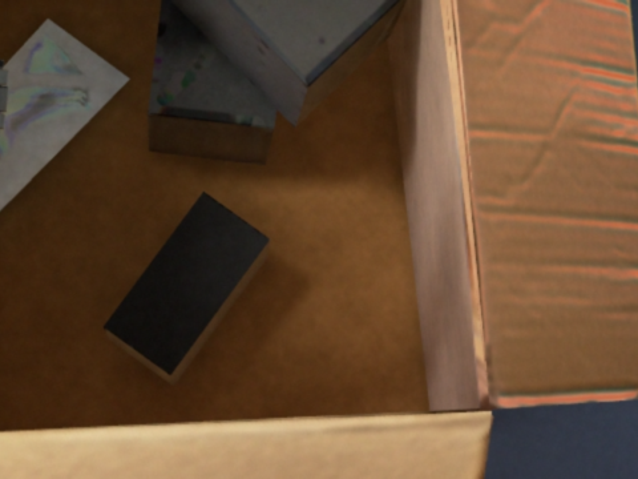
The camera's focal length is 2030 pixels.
For this image, is the dark grey box near (192, 112) less than 71 centimetres away from the camera?
Answer:
no
Ranking the surface at (362, 312) and the surface at (285, 56) by distance from the camera, which comes out farther?
Answer:
the surface at (362, 312)
Tell me the distance from the viewpoint to the small black box near (185, 280). Give it in centimeters.
Answer:
around 112.7 centimetres
In three-dimensional space, how far apart are the surface at (285, 56) and the dark grey box near (192, 112) (centimeters)?
Answer:
around 9.9 centimetres
Which sits closer to the camera, the surface at (634, 174) or the surface at (277, 157), in this frame?
Answer:
the surface at (634, 174)
For the surface at (140, 248) and the surface at (487, 47), which is farther from the camera?
Answer:
the surface at (140, 248)
Would you say the surface at (404, 47) lies more than 280 centimetres from where the camera is?
Answer:
no
The small black box near (185, 280) from the surface at (404, 47), distance (centimeters)?
Answer:
around 17.9 centimetres
